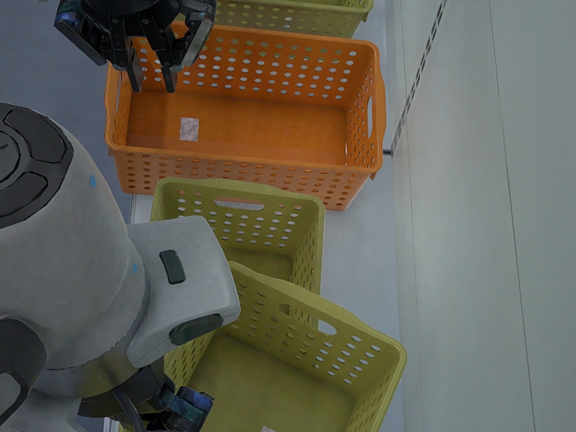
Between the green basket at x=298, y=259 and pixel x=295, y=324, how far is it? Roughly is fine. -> The 3D distance between pixel x=295, y=324 and the green basket at x=298, y=259 comes to 9 inches.
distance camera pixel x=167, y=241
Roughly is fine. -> The camera depth at pixel x=167, y=241 is 22 inches.
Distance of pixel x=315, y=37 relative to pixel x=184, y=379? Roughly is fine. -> Taking depth into account, pixel x=184, y=379 and pixel x=315, y=37 are 17 inches apart.
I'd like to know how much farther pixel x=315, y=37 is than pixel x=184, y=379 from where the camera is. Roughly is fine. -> The extra depth of pixel x=315, y=37 over pixel x=184, y=379 is 10 inches.
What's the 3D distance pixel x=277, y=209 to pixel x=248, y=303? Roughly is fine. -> The estimated distance from pixel x=248, y=303 to pixel x=277, y=209 is 8 inches.
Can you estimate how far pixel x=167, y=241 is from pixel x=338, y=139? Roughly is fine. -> The direct distance between pixel x=338, y=139 and pixel x=167, y=241 works out to 24 inches.
